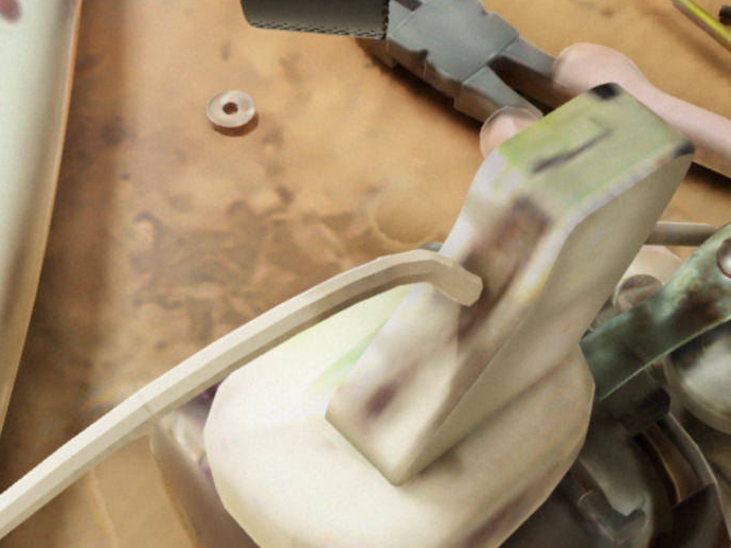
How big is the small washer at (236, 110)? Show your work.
Actual size ≈ 1.4 cm
Opposite edges: (205, 110), (256, 110)
Apparent size = 256 - 205 = 51 px
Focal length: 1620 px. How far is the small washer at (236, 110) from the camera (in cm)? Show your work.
Depth = focal length × actual size / apparent size = 1620 × 1.4 / 51 = 44.5 cm
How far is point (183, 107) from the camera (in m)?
0.46
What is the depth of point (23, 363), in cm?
41.2
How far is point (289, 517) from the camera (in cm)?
27.8
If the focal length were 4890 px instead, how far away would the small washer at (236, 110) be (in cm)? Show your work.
Depth = focal length × actual size / apparent size = 4890 × 1.4 / 51 = 134.2 cm
